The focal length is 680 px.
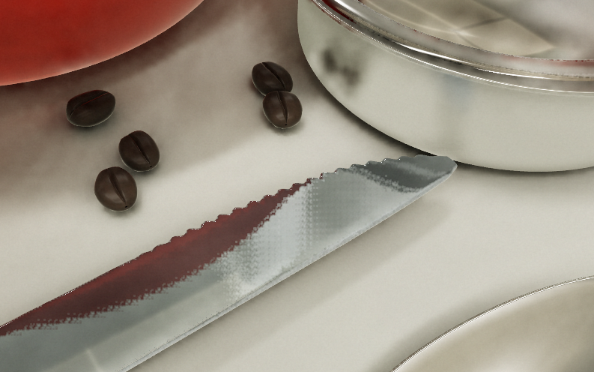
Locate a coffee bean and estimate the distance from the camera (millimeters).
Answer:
[85, 105], 139 millimeters

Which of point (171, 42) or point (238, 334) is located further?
point (171, 42)

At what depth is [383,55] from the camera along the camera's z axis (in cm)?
12.7

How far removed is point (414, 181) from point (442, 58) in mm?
21

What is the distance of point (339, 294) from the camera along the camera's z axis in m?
0.116

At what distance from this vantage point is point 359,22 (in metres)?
0.121

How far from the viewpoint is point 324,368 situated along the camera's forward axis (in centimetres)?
10.7

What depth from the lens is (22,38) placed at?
0.117m

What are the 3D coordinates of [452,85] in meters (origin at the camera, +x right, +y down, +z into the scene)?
(0.028, -0.018, 0.122)

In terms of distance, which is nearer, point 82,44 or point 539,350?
point 539,350

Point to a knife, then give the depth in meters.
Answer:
[314,211], 0.112 meters

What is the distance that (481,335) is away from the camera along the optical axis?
0.093 meters

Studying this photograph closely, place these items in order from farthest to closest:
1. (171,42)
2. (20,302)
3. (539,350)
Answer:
(171,42) → (20,302) → (539,350)

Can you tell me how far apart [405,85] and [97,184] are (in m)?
0.060

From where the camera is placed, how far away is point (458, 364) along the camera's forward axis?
0.306 feet

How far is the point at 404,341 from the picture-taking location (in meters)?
0.111

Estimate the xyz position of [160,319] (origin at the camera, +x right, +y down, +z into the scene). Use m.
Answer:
(-0.019, 0.019, 0.096)

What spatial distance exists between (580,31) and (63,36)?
92mm

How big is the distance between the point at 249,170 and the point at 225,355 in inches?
1.62
